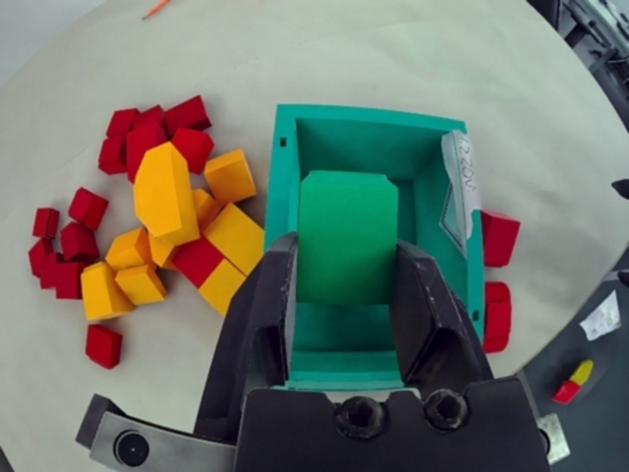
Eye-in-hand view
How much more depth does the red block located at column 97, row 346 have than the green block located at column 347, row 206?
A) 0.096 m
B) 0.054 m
A)
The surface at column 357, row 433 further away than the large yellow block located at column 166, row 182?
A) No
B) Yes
A)
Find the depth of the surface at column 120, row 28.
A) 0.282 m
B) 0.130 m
A)
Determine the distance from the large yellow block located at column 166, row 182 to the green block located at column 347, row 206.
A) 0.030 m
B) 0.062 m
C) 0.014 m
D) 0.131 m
D)
